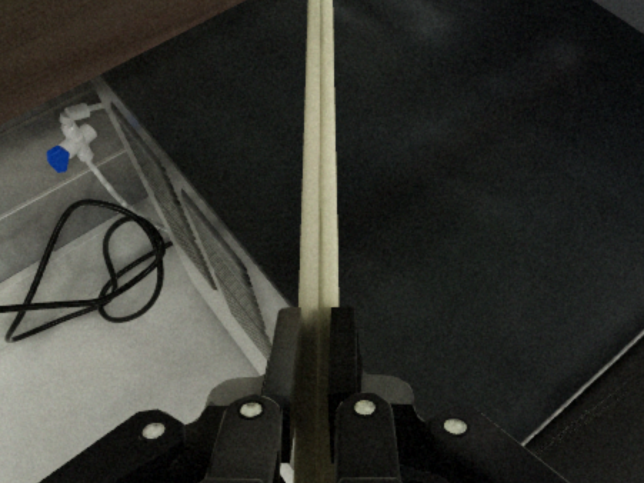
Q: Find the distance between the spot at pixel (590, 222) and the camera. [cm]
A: around 41.2 cm
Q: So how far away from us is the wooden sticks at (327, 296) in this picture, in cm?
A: around 17.5 cm
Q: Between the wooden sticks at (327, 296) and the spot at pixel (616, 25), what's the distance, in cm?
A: around 45.1 cm
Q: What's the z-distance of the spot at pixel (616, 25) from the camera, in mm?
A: around 504 mm
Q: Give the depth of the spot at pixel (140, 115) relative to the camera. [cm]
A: around 47.8 cm
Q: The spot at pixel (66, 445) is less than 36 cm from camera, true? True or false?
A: false
